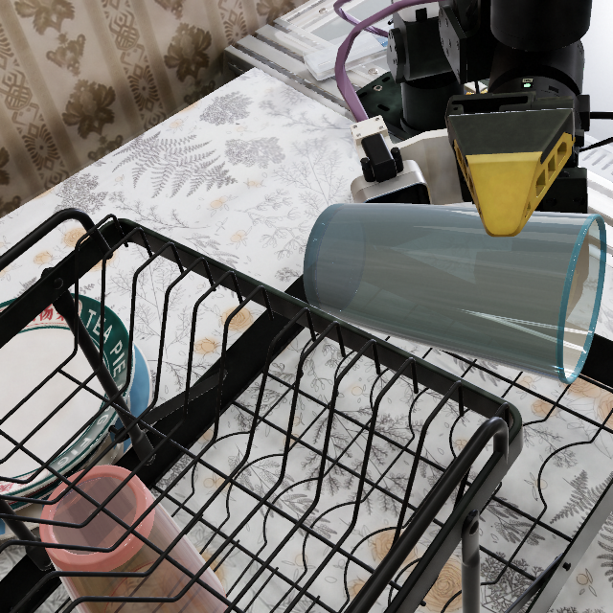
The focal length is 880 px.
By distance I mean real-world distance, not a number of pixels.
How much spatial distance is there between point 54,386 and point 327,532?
254 millimetres

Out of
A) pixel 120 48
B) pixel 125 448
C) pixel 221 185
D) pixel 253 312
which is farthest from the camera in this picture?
pixel 120 48

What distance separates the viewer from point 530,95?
43.8cm

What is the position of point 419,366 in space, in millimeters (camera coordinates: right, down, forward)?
(52, 27, 401)

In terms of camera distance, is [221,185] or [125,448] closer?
[125,448]

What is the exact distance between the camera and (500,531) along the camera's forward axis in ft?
2.00

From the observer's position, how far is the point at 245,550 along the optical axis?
0.60 metres

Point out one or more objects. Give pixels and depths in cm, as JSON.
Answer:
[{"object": "blue grey cup", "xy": [387, 284], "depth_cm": 43.6}, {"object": "black dish rack", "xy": [185, 414], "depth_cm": 46.2}]

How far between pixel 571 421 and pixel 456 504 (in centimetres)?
32.2

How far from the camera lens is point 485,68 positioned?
58.0 centimetres

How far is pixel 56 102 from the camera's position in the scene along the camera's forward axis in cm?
97.3

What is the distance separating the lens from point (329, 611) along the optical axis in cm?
56.3

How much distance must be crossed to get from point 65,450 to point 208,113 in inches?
18.64

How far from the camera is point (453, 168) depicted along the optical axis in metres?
0.51

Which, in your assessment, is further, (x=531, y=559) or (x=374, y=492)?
(x=374, y=492)

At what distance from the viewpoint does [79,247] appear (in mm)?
493

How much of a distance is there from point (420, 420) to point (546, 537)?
0.13 metres

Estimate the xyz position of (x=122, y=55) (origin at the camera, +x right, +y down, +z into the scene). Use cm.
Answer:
(-21.0, -28.6, 99.6)
